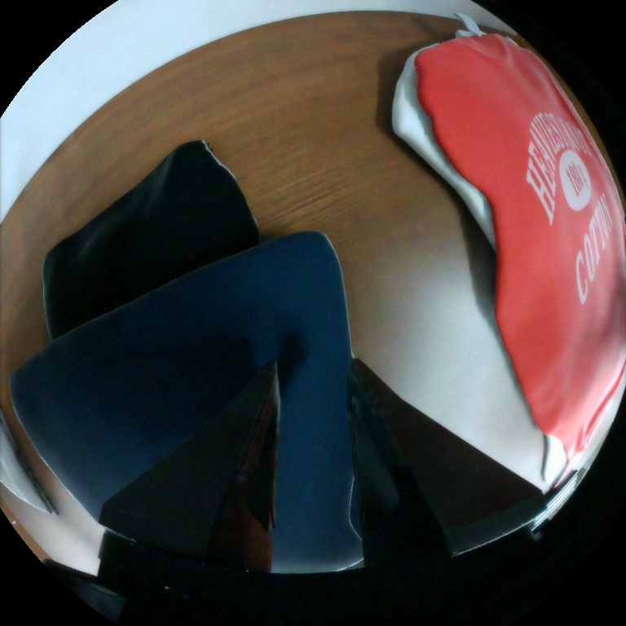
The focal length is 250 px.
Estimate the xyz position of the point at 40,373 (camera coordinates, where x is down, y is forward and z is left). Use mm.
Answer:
(40, 94, 180)

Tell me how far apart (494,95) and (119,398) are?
0.354 meters

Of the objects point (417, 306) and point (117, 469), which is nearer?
point (117, 469)

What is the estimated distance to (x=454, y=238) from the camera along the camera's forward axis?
0.552 feet

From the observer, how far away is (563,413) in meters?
0.171

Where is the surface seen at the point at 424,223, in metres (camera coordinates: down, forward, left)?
(-0.065, 0.166, -0.081)

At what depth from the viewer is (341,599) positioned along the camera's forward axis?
0.016 m

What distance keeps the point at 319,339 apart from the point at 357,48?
0.917 feet

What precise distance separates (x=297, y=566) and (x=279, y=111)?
34.3 cm

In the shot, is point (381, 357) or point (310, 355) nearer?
point (310, 355)

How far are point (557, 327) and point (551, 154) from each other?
0.174 meters

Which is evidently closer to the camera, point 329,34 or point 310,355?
point 310,355

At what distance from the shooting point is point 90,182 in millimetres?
145

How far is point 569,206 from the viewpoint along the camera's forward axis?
0.467 ft

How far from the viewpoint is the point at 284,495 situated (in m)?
0.116

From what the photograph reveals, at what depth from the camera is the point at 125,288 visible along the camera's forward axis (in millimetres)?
140

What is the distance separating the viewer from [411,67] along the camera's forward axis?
0.134 meters
